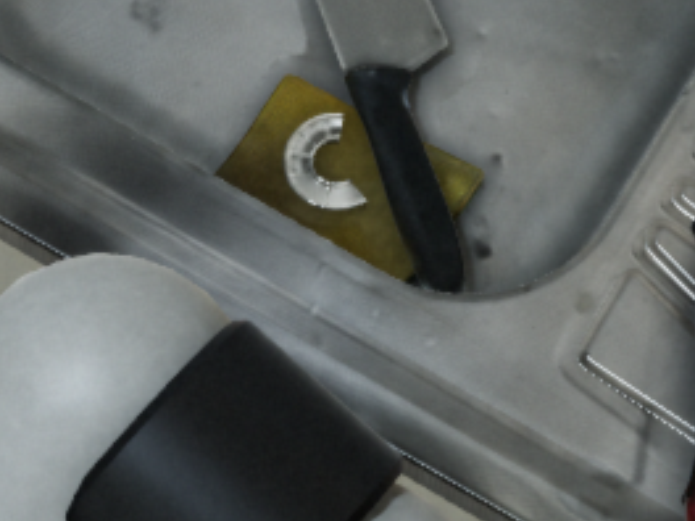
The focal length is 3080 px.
**What distance separates pixel column 596, row 348 from the camera? Answer in cm. No need to be exact.**
137 centimeters

**How much more distant than pixel column 222, row 438 is pixel column 462, row 274? Answer in cm. No need to be exact.**
66 centimeters

**What's the distance from my viewpoint to pixel column 172, row 438? Answer in cm. No need to be exact.**
80 centimeters

**Depth reading at pixel column 117, row 519? Answer in cm. No need to be exact.**
80 centimeters

**Please determine how far apart pixel column 172, row 438 and pixel column 596, row 348 are. Answer in cm. No need to be exact.**
59 centimeters

